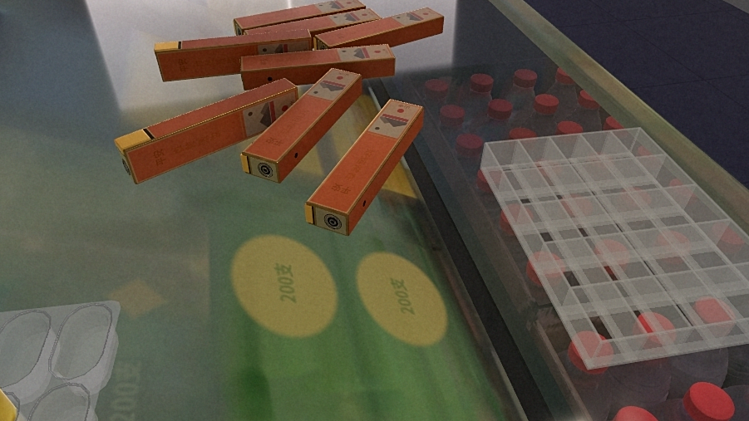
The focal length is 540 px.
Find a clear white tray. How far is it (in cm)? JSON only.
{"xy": [674, 243], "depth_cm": 19.1}
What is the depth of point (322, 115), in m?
0.242
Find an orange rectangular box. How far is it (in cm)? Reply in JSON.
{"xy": [369, 176], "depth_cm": 20.8}
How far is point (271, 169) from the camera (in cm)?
21.8
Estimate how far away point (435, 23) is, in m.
0.327
